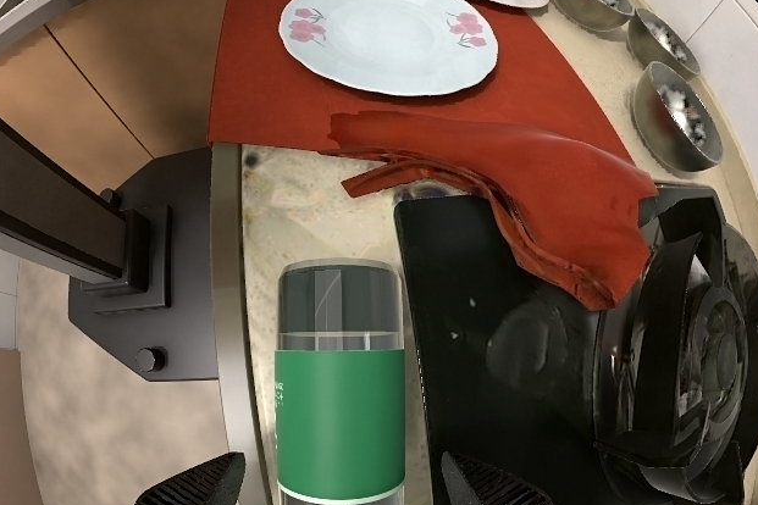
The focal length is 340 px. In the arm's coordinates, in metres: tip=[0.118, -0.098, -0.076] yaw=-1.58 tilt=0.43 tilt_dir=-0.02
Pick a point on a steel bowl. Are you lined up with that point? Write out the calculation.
Steel bowl: pixel (669, 125)
Where the gripper would land: (343, 434)
Error right in the image ≈ 0.265 m
Error up in the image ≈ 0.196 m
Image right, in the arm's axes = (cos(yaw), sin(yaw)) = (cos(-1.58), sin(-1.58)) = (-0.009, -1.000)
Image up, in the arm's axes = (-sin(yaw), cos(yaw)) = (1.000, -0.009)
Move = error right × image right + error up × image up = 0.265 × (-0.009, -1.000) + 0.196 × (1.000, -0.009) = (0.194, -0.267) m
Goal = tip + move = (0.118, -0.098) + (0.194, -0.267) = (0.312, -0.365) m
Distance to move = √(0.194² + (-0.267)²) = 0.330 m
Lined up (within 0.02 m)? 0.330 ≥ 0.02, so no
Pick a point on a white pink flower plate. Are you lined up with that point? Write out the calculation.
White pink flower plate: pixel (363, 28)
Where the gripper would land: (343, 434)
Error right in the image ≈ 0.016 m
Error up in the image ≈ 0.284 m
Image right, in the arm's axes = (cos(yaw), sin(yaw)) = (cos(-1.58), sin(-1.58)) = (-0.009, -1.000)
Image up, in the arm's axes = (-sin(yaw), cos(yaw)) = (1.000, -0.009)
Move = error right × image right + error up × image up = 0.016 × (-0.009, -1.000) + 0.284 × (1.000, -0.009) = (0.284, -0.019) m
Goal = tip + move = (0.118, -0.098) + (0.284, -0.019) = (0.402, -0.117) m
Distance to move = √(0.284² + (-0.019)²) = 0.285 m
Lined up (within 0.02 m)? 0.285 ≥ 0.02, so no
